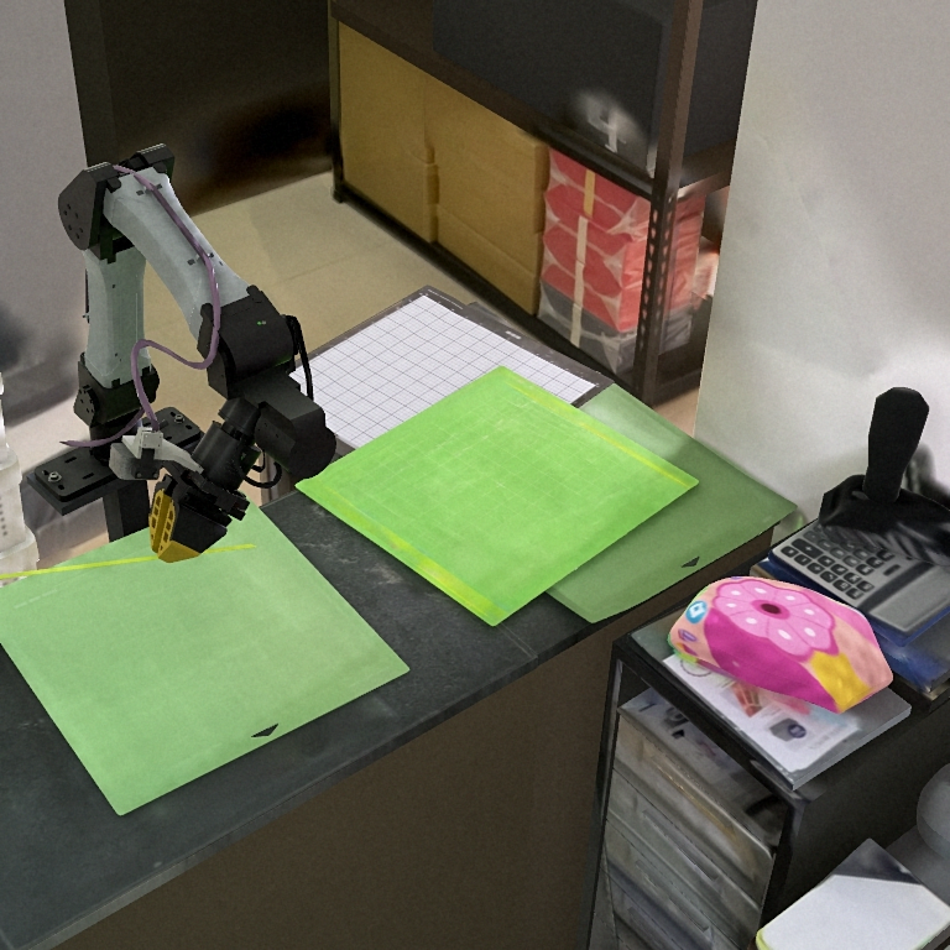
nearest to cam (the white grid cutting mat at 412,337|the green cutting mat at 646,556): the green cutting mat
viewer distance to the colourful printed bag at 797,661: 1.5m
the colourful printed bag at 797,661 real-world length: 0.2m
the drawer at 638,751 range from camera: 1.7m
